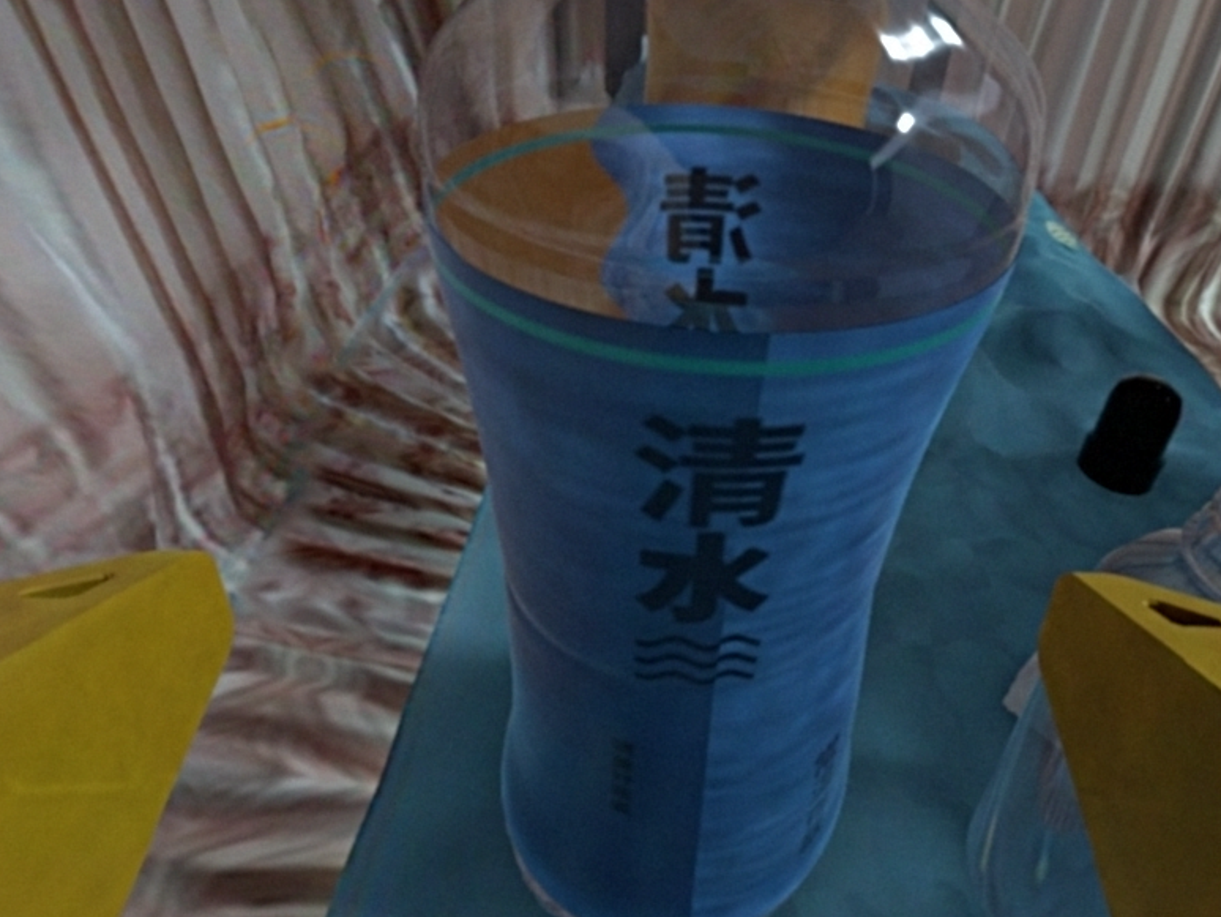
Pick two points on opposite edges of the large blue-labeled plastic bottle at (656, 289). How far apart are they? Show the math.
True span: about 7.4 cm
Edge pixels: (422, 214), (955, 386)
Apparent span = sqrt((955 - 422)^2 + (386 - 214)^2) = 560 px
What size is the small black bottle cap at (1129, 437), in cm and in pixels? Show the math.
True span: about 5.1 cm
Edge pixels: (1108, 489), (1156, 376)
Apparent span = sqrt((1156 - 1108)^2 + (489 - 376)^2) = 123 px
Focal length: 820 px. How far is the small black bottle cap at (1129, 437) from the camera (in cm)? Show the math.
Distance = focal length * true span / apparent span = 820 * 5.1 / 123 = 34.0 cm
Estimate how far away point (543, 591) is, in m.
0.135
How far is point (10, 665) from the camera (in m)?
0.065
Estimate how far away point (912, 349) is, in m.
0.100
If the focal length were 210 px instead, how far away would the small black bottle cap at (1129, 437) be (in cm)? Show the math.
Distance = focal length * true span / apparent span = 210 * 5.1 / 123 = 8.7 cm
